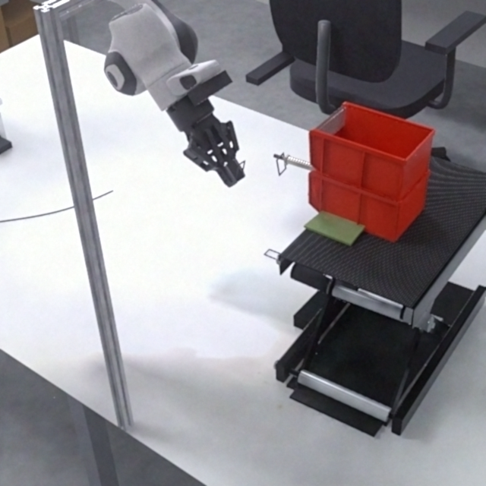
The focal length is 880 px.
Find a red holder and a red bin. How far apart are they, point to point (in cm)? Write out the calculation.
Red holder: pixel (351, 202), depth ~ 140.2 cm
Red bin: pixel (364, 140), depth ~ 144.2 cm
Difference across the image ~ 10.6 cm
Depth difference = 144.2 - 140.2 = 4.0 cm
Straight-line distance = sqrt(difference across the image**2 + depth difference**2) = sqrt(10.6**2 + 4.0**2) = 11.3 cm
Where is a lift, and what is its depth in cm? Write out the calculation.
Position in the image: (350, 372)
Opposite edges: (302, 403), (454, 163)
Apparent size = sqrt((454 - 302)**2 + (403 - 163)**2) = 284 px
True size ~ 49.8 cm
Depth = focal length * true size / apparent size = 880 * 49.8 / 284 = 154.3 cm
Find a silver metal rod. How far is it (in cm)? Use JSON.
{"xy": [300, 164], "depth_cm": 147.5}
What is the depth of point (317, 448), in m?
1.430
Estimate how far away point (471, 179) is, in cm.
152.8
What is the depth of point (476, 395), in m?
1.502
